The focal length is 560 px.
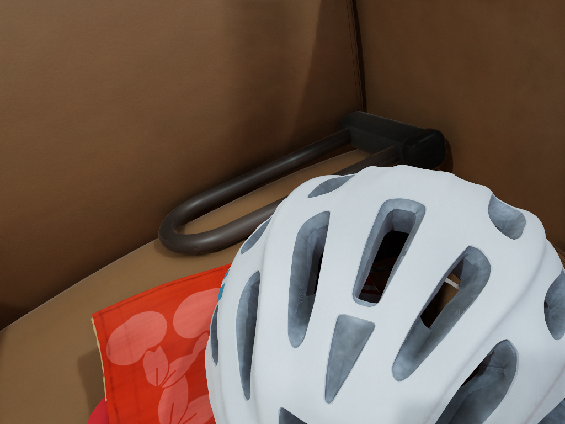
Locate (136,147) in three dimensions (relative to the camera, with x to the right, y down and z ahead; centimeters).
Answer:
(-13.7, -6.1, 52.3)

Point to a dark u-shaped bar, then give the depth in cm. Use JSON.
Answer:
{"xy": [412, 151], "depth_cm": 51.4}

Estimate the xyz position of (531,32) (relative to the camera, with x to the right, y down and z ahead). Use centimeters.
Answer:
(17.2, -12.4, 38.4)

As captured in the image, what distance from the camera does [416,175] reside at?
317 millimetres

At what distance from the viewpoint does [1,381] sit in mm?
472

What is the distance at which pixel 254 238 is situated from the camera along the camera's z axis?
0.340m

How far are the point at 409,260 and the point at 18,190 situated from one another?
1.239 feet

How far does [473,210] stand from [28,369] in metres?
0.390

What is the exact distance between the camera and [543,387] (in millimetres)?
239

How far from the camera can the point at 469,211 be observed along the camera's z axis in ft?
0.952

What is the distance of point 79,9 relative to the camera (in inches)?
18.06

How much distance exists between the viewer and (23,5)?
0.443 meters

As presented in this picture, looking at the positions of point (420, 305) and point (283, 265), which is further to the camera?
point (283, 265)

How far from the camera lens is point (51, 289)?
591mm

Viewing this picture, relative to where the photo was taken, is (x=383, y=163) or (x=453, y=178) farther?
(x=383, y=163)

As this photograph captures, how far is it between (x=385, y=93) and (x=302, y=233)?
1.184 feet

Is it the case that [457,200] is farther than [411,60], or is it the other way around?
[411,60]

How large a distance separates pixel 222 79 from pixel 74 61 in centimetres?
13.4
